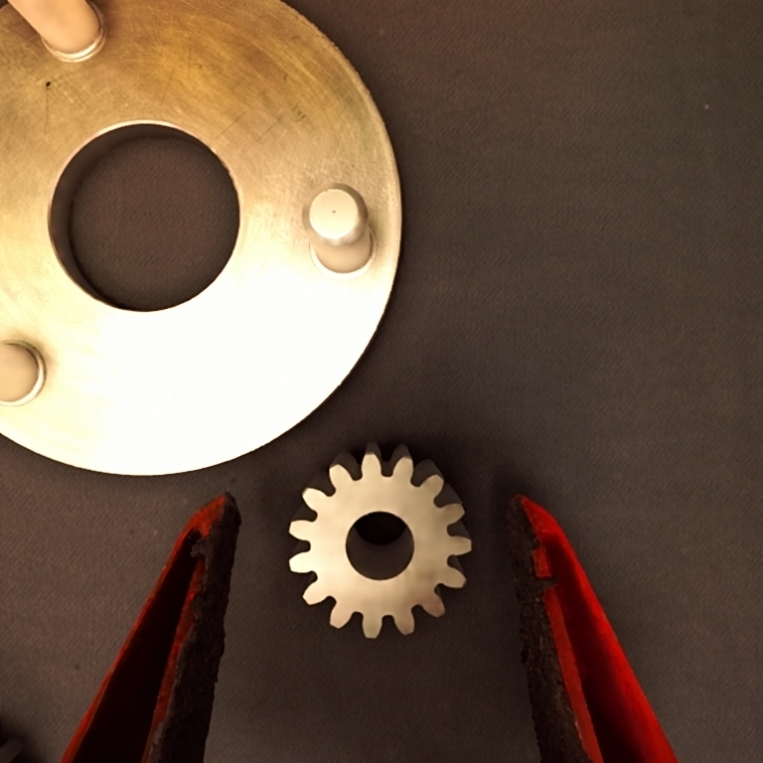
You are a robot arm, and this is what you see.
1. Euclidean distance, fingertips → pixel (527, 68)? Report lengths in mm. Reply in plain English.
I'd put it at 129 millimetres.
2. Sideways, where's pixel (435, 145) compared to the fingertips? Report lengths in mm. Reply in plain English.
16 millimetres right.
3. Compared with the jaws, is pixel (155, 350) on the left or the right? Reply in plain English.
Left, that's it.
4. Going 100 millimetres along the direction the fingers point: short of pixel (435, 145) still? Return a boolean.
false
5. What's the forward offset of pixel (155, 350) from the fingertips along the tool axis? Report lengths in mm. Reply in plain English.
About 35 millimetres.
